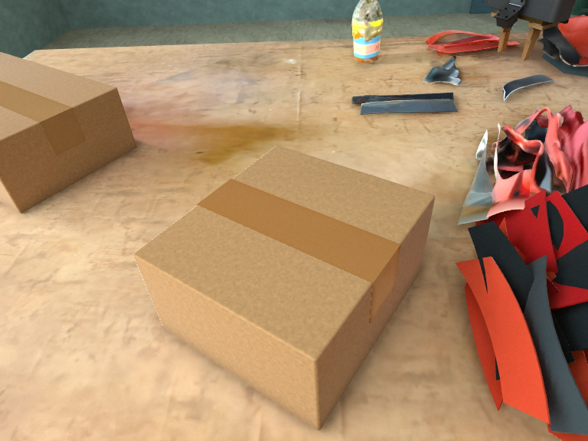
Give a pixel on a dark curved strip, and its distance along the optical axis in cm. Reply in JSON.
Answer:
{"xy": [527, 82], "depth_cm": 76.7}

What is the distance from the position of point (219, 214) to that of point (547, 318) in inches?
10.80

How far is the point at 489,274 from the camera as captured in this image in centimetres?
38.3

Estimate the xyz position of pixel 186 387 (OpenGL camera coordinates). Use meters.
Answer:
(-0.092, -0.143, -0.369)

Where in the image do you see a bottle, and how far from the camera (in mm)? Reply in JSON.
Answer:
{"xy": [373, 47], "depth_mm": 876}

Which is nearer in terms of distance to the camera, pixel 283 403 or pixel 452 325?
pixel 283 403

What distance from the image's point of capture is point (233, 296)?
313 mm

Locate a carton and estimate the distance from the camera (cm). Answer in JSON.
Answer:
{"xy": [314, 294], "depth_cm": 31.0}

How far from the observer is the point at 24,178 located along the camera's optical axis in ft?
1.832

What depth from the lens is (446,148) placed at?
634mm

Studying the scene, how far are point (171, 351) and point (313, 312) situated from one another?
17.1 cm

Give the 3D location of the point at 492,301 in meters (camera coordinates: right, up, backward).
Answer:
(0.169, -0.069, -0.368)

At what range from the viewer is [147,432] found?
13.48 inches

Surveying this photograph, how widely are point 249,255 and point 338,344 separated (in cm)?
10.0

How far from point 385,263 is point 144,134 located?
1.763 feet

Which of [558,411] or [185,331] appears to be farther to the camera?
[185,331]

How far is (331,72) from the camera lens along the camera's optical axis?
2.877ft

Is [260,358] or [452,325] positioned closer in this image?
[260,358]

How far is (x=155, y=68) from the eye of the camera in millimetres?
952

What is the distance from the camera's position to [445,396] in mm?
350
